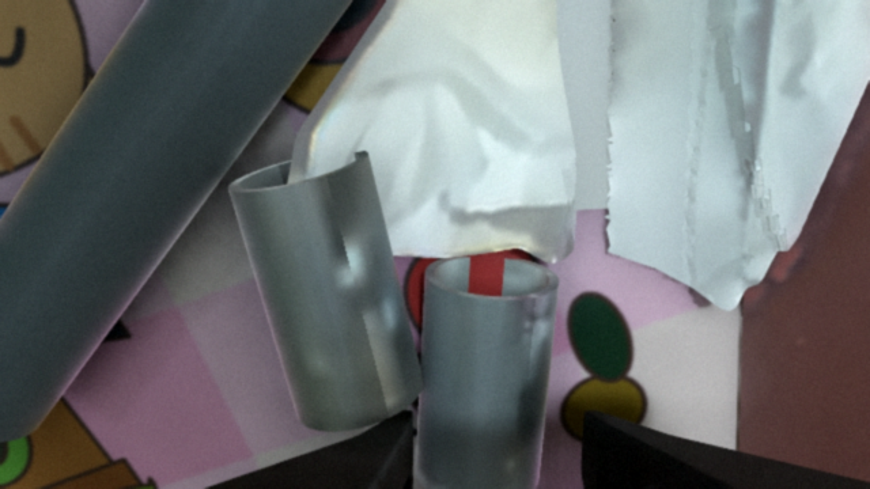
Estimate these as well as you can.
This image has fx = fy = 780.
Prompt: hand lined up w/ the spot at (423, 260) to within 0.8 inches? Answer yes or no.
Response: no

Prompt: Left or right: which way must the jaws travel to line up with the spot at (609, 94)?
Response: right

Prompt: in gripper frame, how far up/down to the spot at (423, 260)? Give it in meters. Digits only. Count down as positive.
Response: -0.035

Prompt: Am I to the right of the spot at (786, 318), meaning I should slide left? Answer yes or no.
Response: no

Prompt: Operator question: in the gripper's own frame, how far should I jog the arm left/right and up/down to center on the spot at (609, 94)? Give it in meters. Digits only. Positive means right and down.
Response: 0.021, -0.069

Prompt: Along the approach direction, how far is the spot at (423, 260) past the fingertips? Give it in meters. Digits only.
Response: 0.012

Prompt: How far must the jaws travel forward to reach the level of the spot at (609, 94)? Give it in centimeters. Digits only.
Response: 1.0

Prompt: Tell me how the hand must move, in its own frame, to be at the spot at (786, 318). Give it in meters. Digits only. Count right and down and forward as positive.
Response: 0.061, -0.022, 0.011

